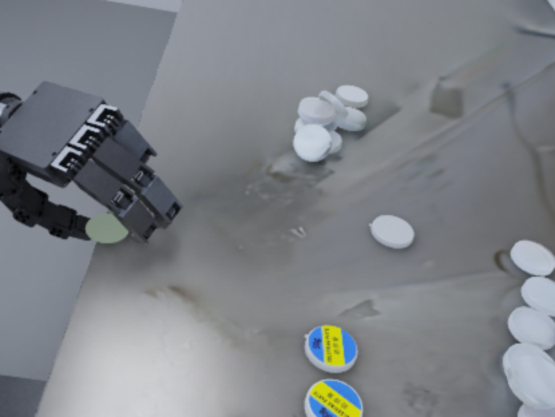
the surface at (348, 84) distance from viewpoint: 1029 mm.
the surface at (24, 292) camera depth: 1496 mm.
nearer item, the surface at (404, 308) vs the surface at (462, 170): The surface at (404, 308).
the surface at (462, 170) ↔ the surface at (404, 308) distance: 305 mm.
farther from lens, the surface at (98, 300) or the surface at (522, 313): The surface at (522, 313).
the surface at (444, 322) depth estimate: 664 mm.
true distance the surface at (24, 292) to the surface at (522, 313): 1210 mm.
